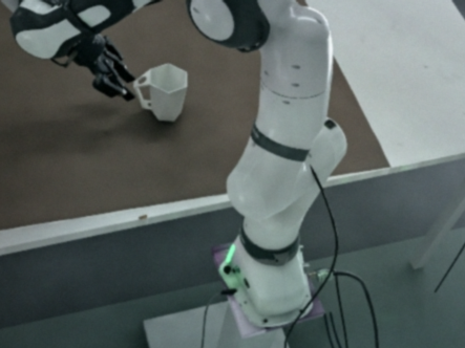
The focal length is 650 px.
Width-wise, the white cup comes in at 0.11 m.
